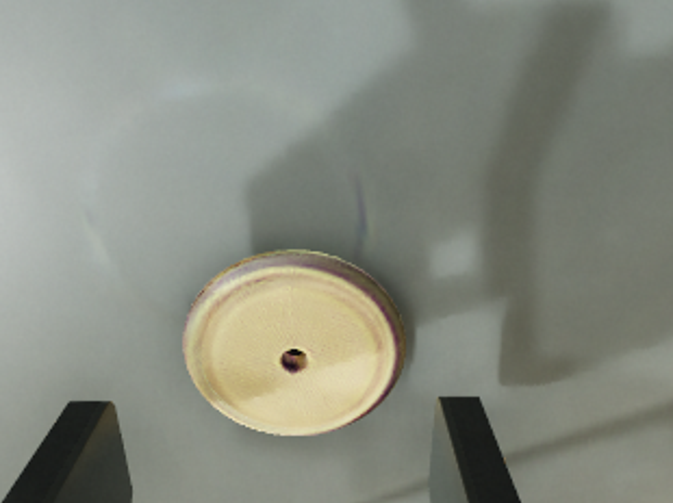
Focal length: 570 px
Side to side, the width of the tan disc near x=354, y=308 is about 4.1 cm.
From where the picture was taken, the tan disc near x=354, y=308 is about 10.0 cm away.
